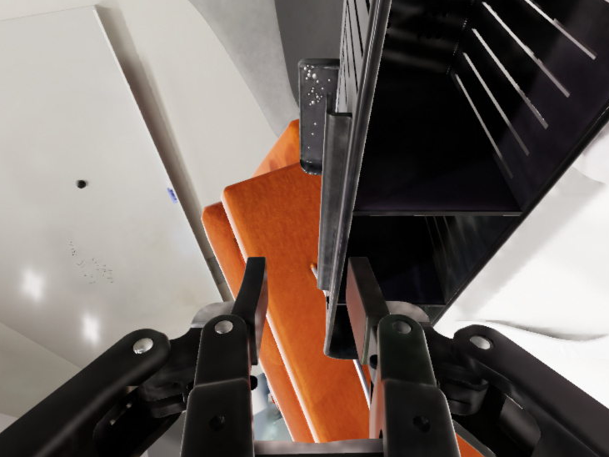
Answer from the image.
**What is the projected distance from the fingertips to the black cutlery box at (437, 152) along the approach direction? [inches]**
0.6 in

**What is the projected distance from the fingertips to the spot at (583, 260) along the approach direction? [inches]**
0.6 in

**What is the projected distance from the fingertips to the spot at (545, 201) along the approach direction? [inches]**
1.3 in

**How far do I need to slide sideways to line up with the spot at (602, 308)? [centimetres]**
right by 13.6 cm

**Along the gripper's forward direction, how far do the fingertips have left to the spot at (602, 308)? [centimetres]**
0.6 cm

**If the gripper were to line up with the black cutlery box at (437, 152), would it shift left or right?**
right

